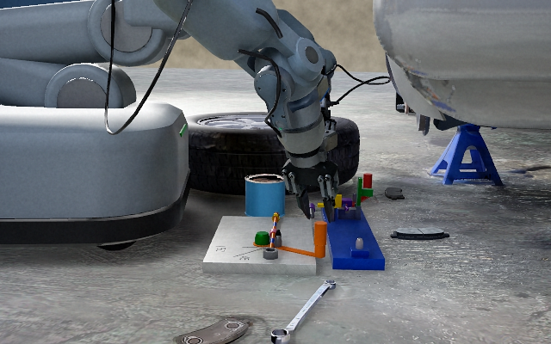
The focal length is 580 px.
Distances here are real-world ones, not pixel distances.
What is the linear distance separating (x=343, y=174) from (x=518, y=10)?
3.828ft

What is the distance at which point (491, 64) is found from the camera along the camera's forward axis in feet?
1.763

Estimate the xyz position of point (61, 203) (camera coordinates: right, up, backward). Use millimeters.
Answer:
(-365, -54, -994)

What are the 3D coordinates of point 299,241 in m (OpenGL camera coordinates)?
(0.047, -0.137, -1.149)

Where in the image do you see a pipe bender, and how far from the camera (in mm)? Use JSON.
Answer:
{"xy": [294, 258], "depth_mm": 1052}

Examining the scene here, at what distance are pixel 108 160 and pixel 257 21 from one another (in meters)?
0.391

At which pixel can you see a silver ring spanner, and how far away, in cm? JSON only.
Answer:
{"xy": [279, 336], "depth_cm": 76.1}

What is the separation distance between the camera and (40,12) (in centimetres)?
113.1

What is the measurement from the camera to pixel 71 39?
3.731 feet

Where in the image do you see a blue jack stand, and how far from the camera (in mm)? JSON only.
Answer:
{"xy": [480, 163], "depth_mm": 1923}

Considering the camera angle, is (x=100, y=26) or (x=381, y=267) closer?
(x=381, y=267)

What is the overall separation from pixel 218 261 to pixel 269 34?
433 millimetres

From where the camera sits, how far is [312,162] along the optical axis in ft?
3.036

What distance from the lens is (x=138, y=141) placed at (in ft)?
3.357

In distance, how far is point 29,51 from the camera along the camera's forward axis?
3.727ft

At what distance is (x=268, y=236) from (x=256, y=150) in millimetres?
450

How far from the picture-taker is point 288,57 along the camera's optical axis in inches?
31.81

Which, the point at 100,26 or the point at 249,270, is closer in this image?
the point at 249,270

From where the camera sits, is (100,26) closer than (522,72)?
No

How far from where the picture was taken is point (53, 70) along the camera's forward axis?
1.153 metres
